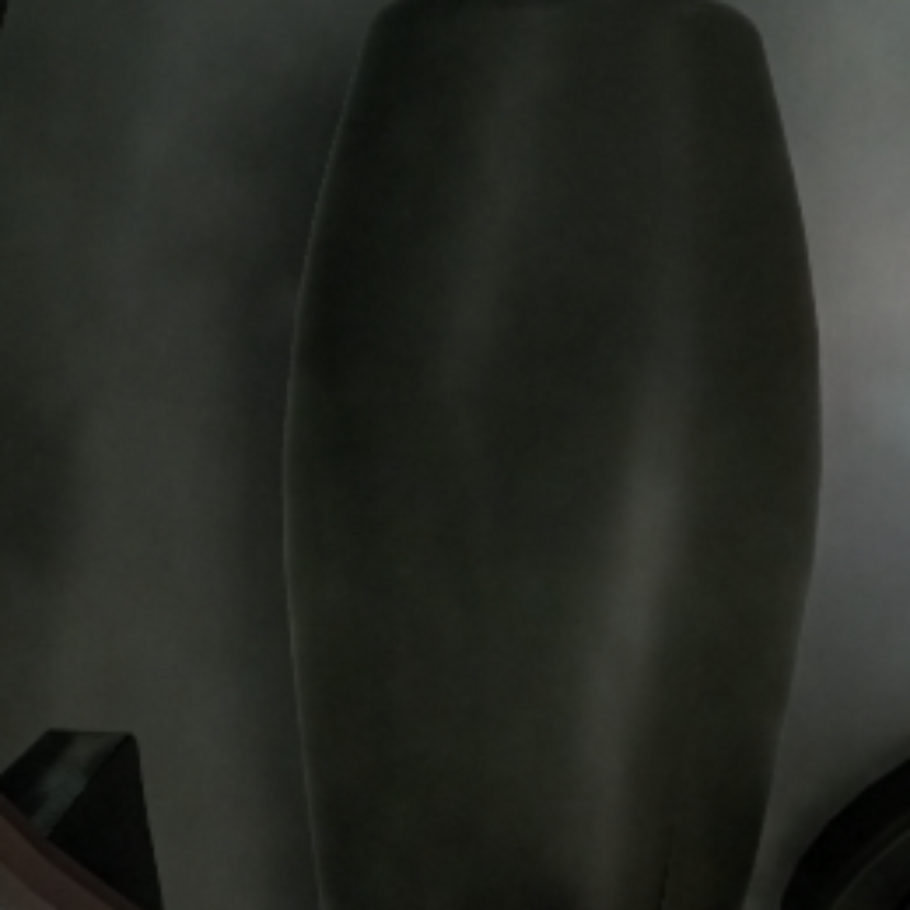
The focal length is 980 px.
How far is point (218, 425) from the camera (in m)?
0.086
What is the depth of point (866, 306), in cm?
8.9
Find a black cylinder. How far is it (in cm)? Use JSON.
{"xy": [477, 439], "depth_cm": 5.1}
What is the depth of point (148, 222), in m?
0.079
